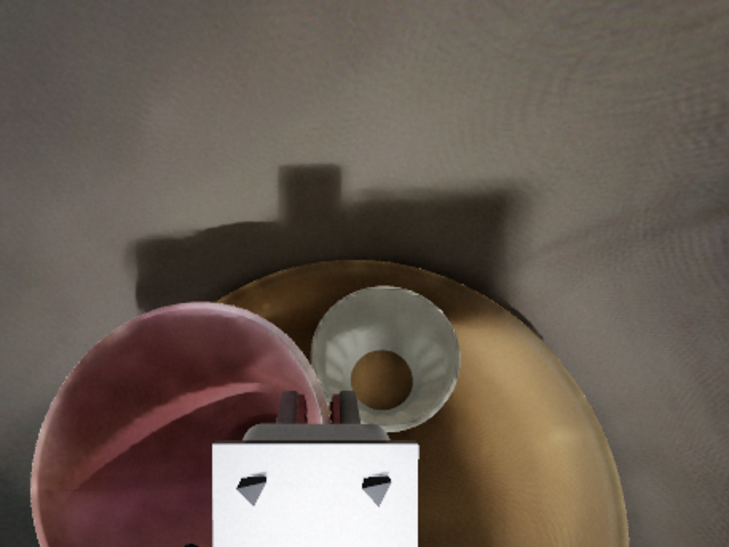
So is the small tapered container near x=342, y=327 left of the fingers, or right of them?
Looks like right.

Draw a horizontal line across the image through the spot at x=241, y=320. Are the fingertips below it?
Yes.

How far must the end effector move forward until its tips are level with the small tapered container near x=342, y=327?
That'd be 3.6 in.

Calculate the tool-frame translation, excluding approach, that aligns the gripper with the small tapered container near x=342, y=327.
It's 0.5 in right and 0.6 in down.

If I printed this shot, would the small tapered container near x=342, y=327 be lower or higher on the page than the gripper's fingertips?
In the shot, the small tapered container near x=342, y=327 appears higher than the gripper's fingertips.

